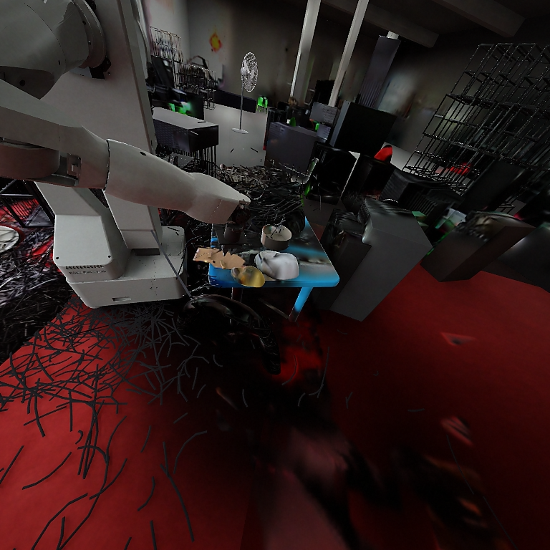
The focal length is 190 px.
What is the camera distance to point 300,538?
0.663 m

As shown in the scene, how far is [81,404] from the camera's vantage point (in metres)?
0.792

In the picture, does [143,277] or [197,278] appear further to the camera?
[197,278]

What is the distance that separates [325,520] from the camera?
704 millimetres

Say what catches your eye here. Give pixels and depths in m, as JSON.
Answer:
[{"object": "short round container", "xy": [276, 244], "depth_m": 0.941}, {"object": "scattered black strips", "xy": [28, 286], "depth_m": 1.050}]

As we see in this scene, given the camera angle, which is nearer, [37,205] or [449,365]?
[449,365]

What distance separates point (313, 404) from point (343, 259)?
30.24 inches

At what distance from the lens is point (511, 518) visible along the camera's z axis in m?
0.810

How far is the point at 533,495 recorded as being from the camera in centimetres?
87.9

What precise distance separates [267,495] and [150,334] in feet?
2.880

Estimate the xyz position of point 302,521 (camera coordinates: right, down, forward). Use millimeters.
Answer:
(99, 886, 691)

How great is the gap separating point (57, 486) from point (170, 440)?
332 millimetres

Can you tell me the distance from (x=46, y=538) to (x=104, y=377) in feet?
1.474

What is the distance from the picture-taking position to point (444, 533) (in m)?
0.741

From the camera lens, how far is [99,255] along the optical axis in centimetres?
87.5

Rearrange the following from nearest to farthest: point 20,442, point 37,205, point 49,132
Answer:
point 49,132, point 20,442, point 37,205

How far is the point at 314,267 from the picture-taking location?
0.937 metres

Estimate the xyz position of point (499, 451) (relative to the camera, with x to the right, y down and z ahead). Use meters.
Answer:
(1.145, 0.900, 0.980)
